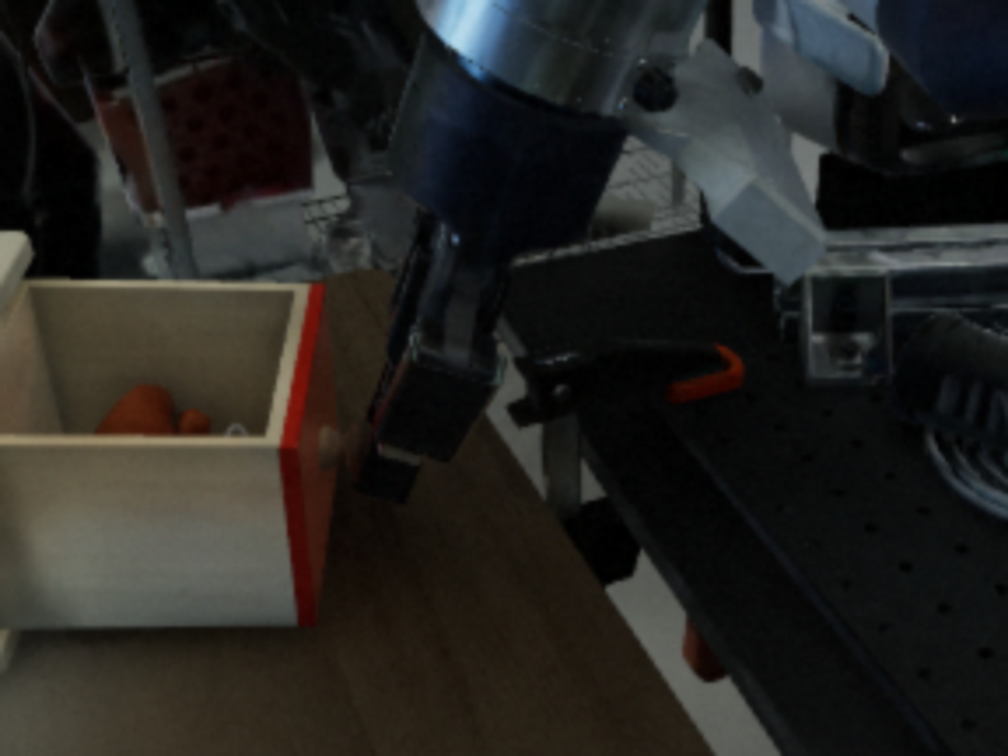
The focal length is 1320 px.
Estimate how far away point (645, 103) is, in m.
0.410
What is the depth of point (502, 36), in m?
0.393
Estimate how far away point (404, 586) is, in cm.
52.8
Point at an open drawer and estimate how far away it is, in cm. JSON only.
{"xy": [229, 558], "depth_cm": 48.4}
